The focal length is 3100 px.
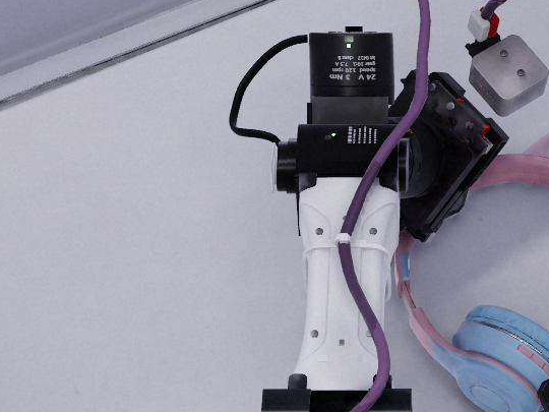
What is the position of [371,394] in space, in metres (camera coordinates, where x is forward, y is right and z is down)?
(1.801, 0.056, 0.109)

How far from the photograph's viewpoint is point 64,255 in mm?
2306

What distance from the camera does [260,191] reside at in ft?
7.622

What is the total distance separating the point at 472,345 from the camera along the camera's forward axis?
85.41 inches

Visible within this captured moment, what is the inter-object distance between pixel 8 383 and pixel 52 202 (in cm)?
15.2

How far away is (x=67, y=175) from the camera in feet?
7.679

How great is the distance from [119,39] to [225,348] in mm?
292

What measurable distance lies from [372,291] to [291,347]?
34.5cm

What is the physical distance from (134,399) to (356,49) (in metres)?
0.338

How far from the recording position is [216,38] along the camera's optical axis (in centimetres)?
239.4

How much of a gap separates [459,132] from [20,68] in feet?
1.362

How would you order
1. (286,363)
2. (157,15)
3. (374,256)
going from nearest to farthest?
(374,256)
(286,363)
(157,15)

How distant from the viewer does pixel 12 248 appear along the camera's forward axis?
2312 millimetres

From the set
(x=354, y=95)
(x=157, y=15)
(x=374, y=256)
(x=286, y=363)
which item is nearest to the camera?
(x=374, y=256)

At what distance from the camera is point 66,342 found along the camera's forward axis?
2.270 m

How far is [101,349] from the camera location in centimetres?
226.5

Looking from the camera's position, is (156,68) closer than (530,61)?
No

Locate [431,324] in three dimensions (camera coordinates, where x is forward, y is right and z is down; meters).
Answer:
(2.259, 0.115, 0.086)

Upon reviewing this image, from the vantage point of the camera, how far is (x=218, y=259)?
2.296 meters

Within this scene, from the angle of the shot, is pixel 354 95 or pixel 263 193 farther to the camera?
pixel 263 193

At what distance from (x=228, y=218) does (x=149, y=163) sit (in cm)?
7.8

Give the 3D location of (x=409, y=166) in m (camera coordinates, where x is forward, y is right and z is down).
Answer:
(2.111, 0.092, -0.027)
